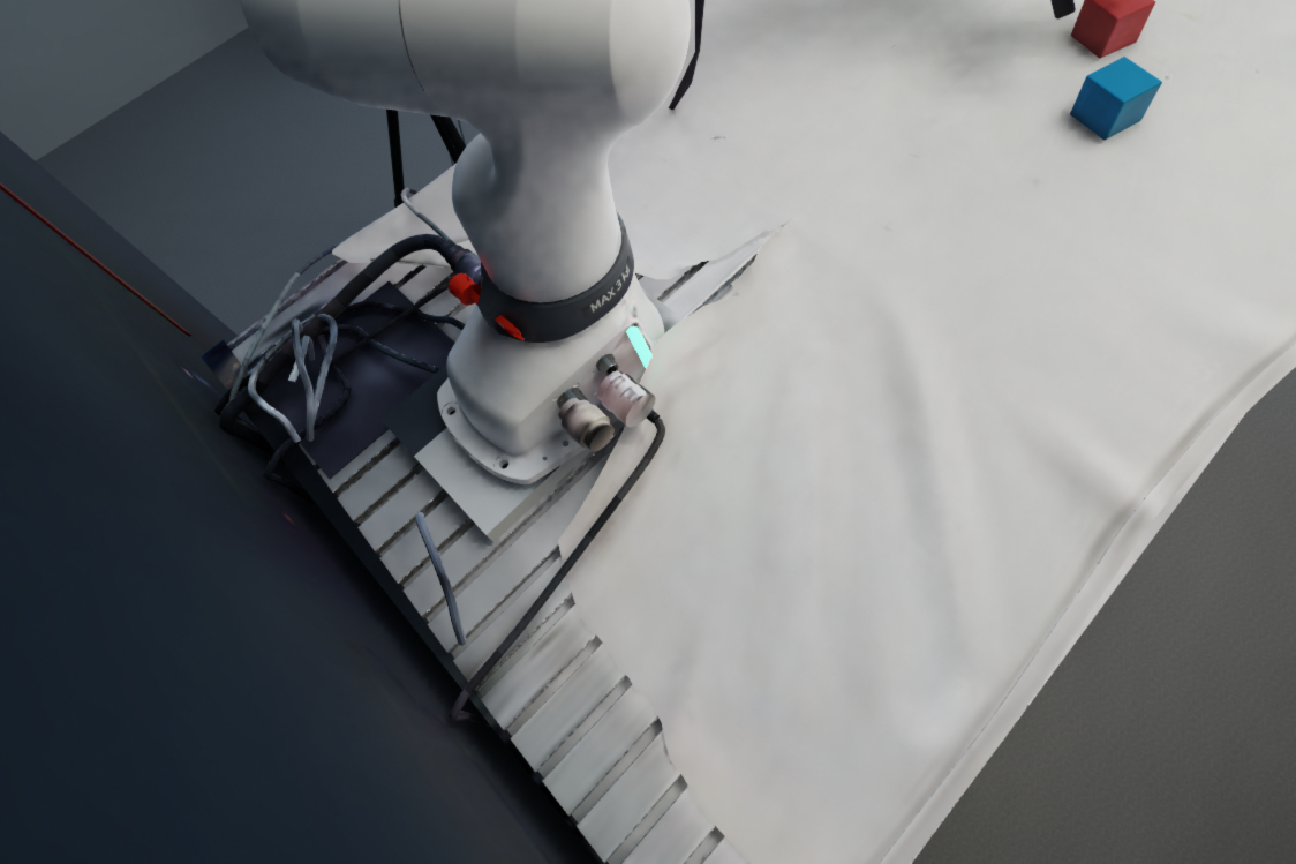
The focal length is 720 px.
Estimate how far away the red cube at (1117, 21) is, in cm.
80.9
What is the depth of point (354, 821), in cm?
33.3
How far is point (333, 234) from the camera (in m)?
1.910
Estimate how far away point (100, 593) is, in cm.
30.8
